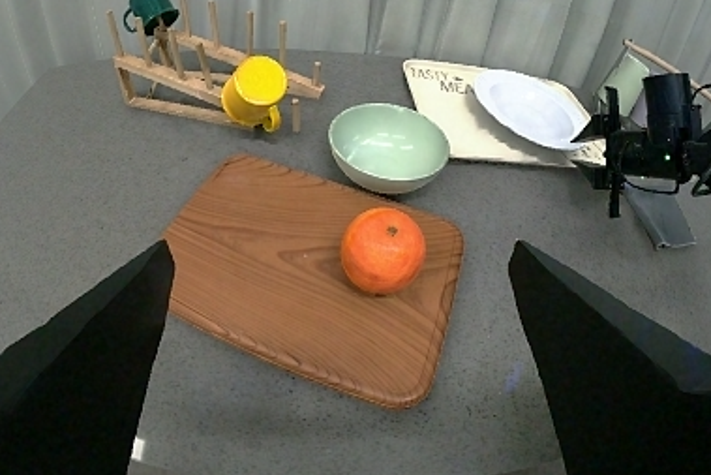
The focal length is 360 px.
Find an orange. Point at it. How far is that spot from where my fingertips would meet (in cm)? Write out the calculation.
Where the fingertips would meet: pixel (345, 264), depth ~ 8.5 cm
Orange: pixel (378, 254), depth ~ 27.6 cm
Ahead = object depth - fingertip depth = 27.6 - 8.5 = 19.1 cm
Right of the fingertips ~ 3.3 cm
Down from the fingertips ~ 2.6 cm
Straight-line distance = sqrt(ahead**2 + right**2 + down**2) = sqrt(19.1**2 + 3.3**2 + 2.6**2) = 19.6 cm
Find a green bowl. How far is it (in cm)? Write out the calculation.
Location: (366, 134)
Opposite edges: (332, 148), (450, 148)
Size in the image = 450 - 332 = 118 px
True size ~ 14.4 cm
Distance = focal length * true size / size in the image = 360 * 14.4 / 118 = 43.9 cm
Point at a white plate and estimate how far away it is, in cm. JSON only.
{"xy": [522, 107], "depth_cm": 57.0}
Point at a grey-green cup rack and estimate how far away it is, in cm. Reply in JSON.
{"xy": [597, 98], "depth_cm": 61.2}
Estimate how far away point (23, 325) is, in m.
0.280
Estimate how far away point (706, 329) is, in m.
0.294
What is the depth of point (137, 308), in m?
0.065
